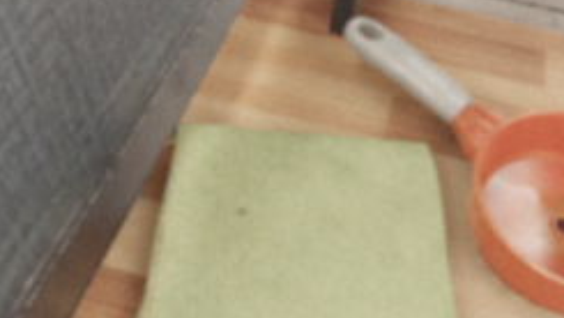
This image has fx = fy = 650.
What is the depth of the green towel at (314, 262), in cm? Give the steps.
Actual span ≈ 10.5 cm
Edges: (152, 249), (448, 274)
Apparent span = √((448 - 152)² + (274 - 249)²) = 297 px
Distance from the camera = focal length · actual span / apparent span = 650 · 10.5 / 297 = 23.0 cm
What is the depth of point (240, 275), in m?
0.222
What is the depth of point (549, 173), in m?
0.283
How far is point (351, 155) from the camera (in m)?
0.263
